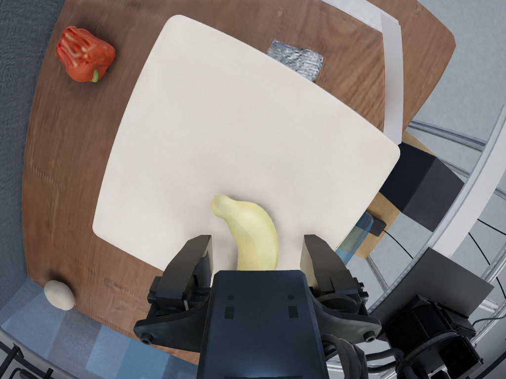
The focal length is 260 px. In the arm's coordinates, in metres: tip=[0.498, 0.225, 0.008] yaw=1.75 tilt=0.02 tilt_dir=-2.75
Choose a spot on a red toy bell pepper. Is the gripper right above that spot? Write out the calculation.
Red toy bell pepper: at (77, 49)
Spot straight below the gripper: (256, 243)
Error right in the image ≈ -0.156 m
Error up in the image ≈ 0.139 m
Image right, in the arm's axes = (cos(yaw), sin(yaw)) = (cos(1.75), sin(1.75)) = (-0.178, 0.984)
Image up, in the arm's axes = (-sin(yaw), cos(yaw)) = (-0.984, -0.178)
Move = error right · image right + error up · image up = -0.156 · (-0.178, 0.984) + 0.139 · (-0.984, -0.178) = (-0.109, -0.178) m
Target = tip + move = (0.498, 0.225) + (-0.109, -0.178) = (0.389, 0.047) m
Length of the move = √((-0.109)² + (-0.178)²) = 0.209 m
Lined up (within 0.02 m)? 0.209 ≥ 0.02, so no
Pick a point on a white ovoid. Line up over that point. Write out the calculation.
White ovoid: at (63, 295)
Spot straight below the gripper: (256, 243)
Error right in the image ≈ -0.284 m
Error up in the image ≈ -0.165 m
Image right, in the arm's axes = (cos(yaw), sin(yaw)) = (cos(1.75), sin(1.75)) = (-0.178, 0.984)
Image up, in the arm's axes = (-sin(yaw), cos(yaw)) = (-0.984, -0.178)
Move = error right · image right + error up · image up = -0.284 · (-0.178, 0.984) + (-0.165) · (-0.984, -0.178) = (0.213, -0.250) m
Target = tip + move = (0.498, 0.225) + (0.213, -0.250) = (0.711, -0.025) m
Length of the move = √(0.213² + (-0.250)²) = 0.328 m
Lined up before the move (within 0.02 m)? 0.328 ≥ 0.02, so no
